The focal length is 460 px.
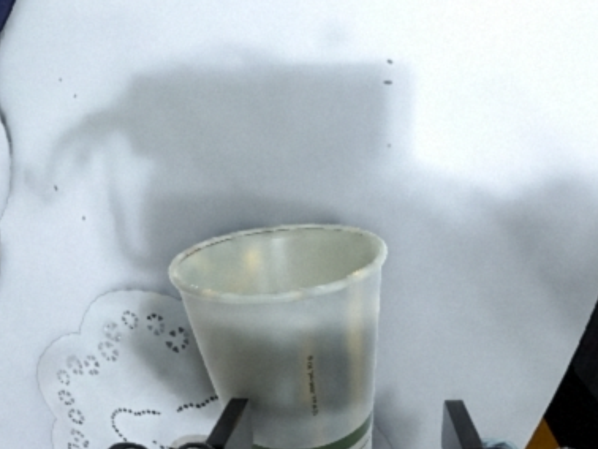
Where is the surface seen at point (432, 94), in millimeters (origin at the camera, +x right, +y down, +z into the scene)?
(64, -62, 205)

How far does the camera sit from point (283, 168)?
0.734 ft

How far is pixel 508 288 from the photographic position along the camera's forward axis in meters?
0.22

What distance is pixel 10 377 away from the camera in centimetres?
28.6

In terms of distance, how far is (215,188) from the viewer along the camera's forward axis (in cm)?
23.1

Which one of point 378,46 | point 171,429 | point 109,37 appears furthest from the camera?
point 171,429

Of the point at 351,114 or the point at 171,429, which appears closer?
the point at 351,114

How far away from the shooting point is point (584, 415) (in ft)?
1.65

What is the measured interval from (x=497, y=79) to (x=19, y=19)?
286 millimetres

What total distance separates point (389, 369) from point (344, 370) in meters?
0.08

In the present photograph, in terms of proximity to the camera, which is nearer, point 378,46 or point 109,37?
point 378,46

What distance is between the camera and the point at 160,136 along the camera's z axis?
0.759 feet

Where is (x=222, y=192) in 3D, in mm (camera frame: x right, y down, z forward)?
(-39, -16, 231)

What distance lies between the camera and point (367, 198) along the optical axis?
0.22 m

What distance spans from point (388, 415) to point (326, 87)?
0.18 m

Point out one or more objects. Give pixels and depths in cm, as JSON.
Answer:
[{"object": "white cup", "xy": [276, 298], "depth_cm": 14.4}]

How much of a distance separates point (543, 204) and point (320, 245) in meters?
0.12

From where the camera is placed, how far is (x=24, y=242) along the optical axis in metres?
0.26
